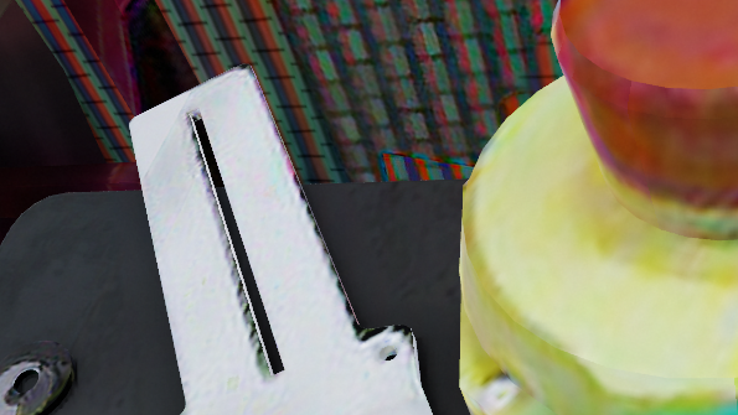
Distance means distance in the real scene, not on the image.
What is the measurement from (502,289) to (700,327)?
0.088ft

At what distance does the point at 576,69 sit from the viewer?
0.123m

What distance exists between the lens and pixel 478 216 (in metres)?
0.151

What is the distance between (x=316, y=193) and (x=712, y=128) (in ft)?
0.521

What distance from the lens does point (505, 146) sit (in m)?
0.158

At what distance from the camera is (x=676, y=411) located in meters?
0.127

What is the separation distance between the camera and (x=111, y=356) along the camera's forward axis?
0.803 ft

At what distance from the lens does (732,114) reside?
112mm

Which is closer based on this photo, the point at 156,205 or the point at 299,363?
the point at 299,363

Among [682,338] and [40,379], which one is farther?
[40,379]

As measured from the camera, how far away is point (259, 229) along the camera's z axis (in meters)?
0.253

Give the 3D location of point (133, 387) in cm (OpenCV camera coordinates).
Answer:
(-5.6, 4.3, 23.6)

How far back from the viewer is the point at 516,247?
143mm

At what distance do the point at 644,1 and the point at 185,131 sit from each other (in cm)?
18.8

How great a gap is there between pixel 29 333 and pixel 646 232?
0.179 metres

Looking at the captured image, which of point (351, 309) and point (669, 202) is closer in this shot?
point (669, 202)

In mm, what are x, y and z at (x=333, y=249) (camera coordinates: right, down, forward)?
(-9, 10, 248)
